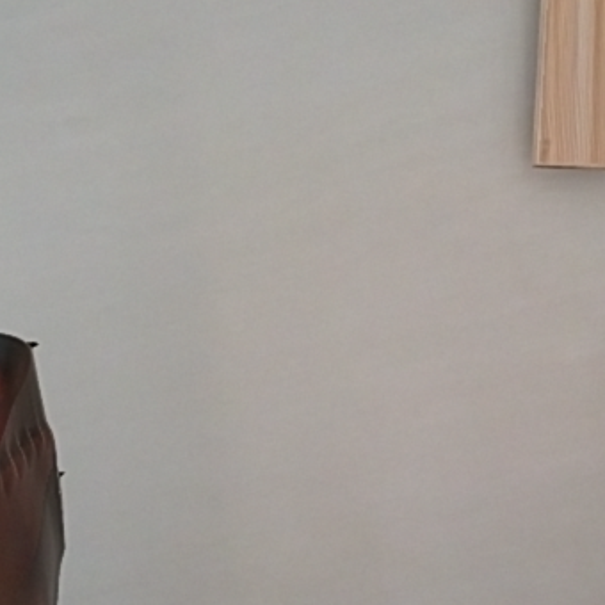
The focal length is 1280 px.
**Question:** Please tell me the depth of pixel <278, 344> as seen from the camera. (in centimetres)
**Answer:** 24.4 centimeters

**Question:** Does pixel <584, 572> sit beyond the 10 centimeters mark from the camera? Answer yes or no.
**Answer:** Yes

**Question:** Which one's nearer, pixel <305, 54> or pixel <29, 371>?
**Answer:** Pixel <29, 371>

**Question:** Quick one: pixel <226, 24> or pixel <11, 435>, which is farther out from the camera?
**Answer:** Pixel <226, 24>

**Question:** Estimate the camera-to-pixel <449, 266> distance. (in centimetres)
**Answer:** 24.2 centimeters

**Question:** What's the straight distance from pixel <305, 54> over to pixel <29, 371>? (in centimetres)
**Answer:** 15.7 centimeters

